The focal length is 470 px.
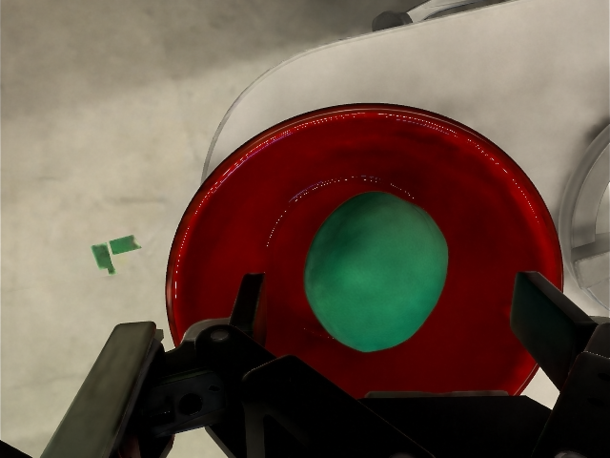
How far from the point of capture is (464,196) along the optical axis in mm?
210

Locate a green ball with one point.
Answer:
(403,249)

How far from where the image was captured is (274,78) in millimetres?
241

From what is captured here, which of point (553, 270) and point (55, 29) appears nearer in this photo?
point (553, 270)

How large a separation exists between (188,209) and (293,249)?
0.072 metres

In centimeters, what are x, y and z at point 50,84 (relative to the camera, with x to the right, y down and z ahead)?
(-35.7, -20.2, 66.4)

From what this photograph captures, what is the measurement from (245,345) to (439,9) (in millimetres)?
308

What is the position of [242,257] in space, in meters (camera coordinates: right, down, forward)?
(-0.030, 0.014, 0.228)

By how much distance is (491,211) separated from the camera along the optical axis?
0.203 m

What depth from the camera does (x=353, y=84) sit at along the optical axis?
9.49 inches

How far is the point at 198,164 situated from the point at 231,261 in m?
0.497

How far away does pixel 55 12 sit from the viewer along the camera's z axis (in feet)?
2.089

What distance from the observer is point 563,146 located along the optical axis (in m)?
0.249

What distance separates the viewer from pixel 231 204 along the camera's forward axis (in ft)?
0.663

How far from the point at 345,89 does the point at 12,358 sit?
80.4 cm

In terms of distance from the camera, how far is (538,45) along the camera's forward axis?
0.235 metres

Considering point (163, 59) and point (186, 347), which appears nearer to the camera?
point (186, 347)

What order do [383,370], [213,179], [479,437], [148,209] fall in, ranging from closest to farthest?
[479,437] → [213,179] → [383,370] → [148,209]
